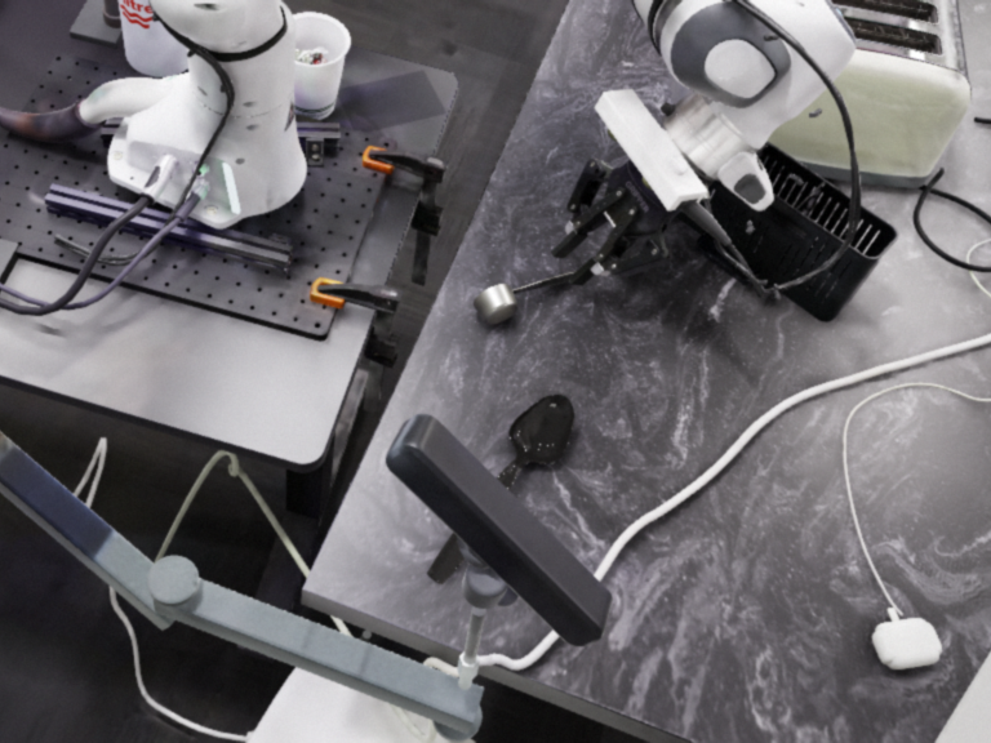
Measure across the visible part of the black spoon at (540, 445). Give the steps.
True size ≈ 5.7 cm
Endpoints: (514, 420), (556, 461)
Size in pixels = sqrt((556 - 514)^2 + (461 - 420)^2) = 59 px
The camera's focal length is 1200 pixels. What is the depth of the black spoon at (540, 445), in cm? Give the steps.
Depth = focal length * true size / size in pixels = 1200 * 5.7 / 59 = 115.9 cm
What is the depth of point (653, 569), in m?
1.127
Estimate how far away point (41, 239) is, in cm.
136.4
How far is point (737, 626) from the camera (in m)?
1.104
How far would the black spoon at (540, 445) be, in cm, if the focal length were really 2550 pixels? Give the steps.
Depth = focal length * true size / size in pixels = 2550 * 5.7 / 59 = 246.4 cm
